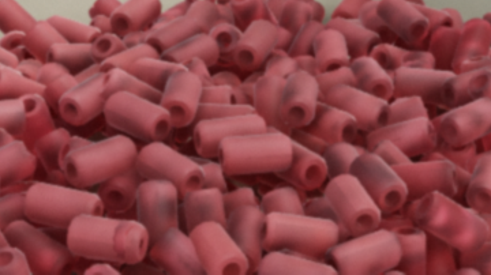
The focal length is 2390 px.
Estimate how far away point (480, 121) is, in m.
0.384
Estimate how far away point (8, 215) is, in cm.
34.4
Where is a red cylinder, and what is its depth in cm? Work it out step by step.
Location: (373, 119)
Opposite edges: (326, 96), (388, 121)
Apparent size = sqrt((388 - 326)**2 + (121 - 96)**2) = 67 px
Real size ~ 1.1 cm
Depth = focal length * real size / apparent size = 2390 * 1.1 / 67 = 39.2 cm
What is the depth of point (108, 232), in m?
0.333
